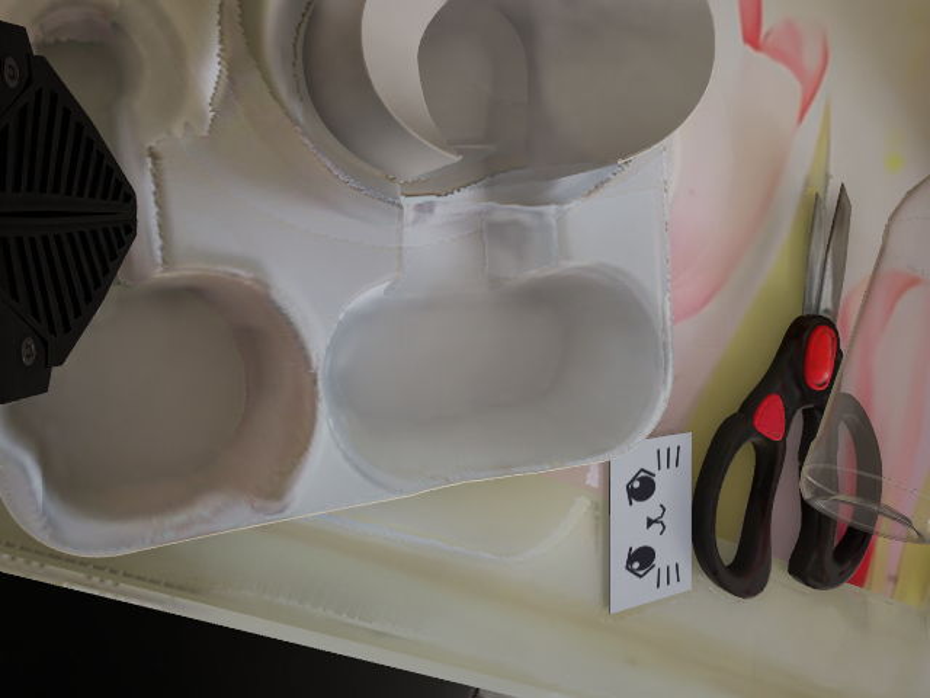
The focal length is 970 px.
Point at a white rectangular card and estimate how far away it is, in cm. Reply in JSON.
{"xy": [640, 474], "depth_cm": 40.1}
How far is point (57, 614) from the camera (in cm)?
68.2
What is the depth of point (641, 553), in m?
0.406
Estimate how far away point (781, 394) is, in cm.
41.5
